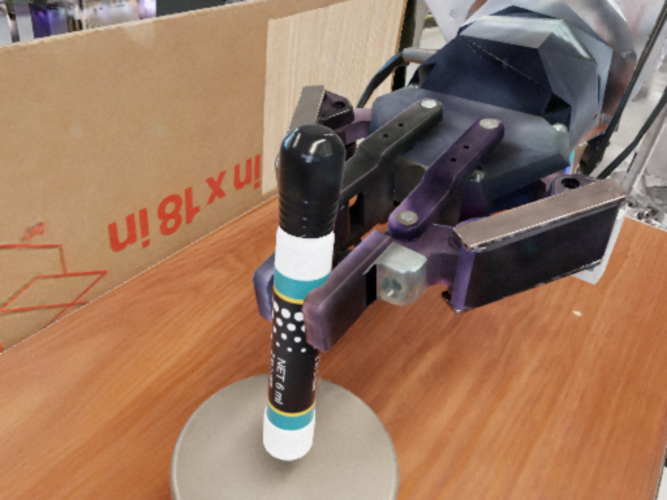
need distance point column 185, row 305 to point column 246, row 104
Give it in cm. Just the number.
Answer: 16.7
If you measured from the camera, would point column 590, row 225 or point column 547, row 315 be closer?
Answer: point column 590, row 225
In this picture, how far from the camera is point column 115, row 210 in cm? Just the number.
Answer: 39.1
What's the z-distance of point column 615, row 319 from the camera in cm? Just the number.
Answer: 44.3
If you measured from the camera, would point column 185, row 305 or point column 246, row 104 be closer?
Answer: point column 185, row 305
quick q: point column 562, row 473 under 17 centimeters from the cam? True or false?
Answer: false
